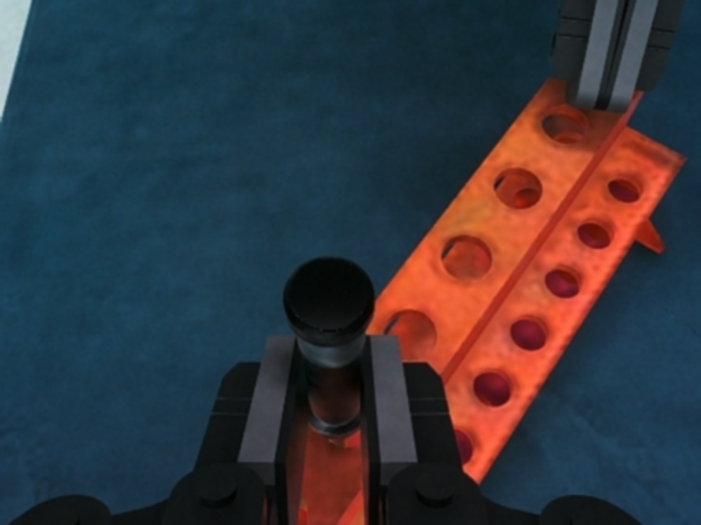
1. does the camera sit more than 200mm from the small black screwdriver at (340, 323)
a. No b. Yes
a
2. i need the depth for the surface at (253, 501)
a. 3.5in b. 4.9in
a
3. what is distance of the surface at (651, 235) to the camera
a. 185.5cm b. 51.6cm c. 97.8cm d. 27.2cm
d
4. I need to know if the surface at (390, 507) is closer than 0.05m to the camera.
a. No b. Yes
a
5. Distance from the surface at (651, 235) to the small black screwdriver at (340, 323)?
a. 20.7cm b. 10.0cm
a
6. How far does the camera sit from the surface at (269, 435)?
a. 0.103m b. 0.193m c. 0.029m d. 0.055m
a
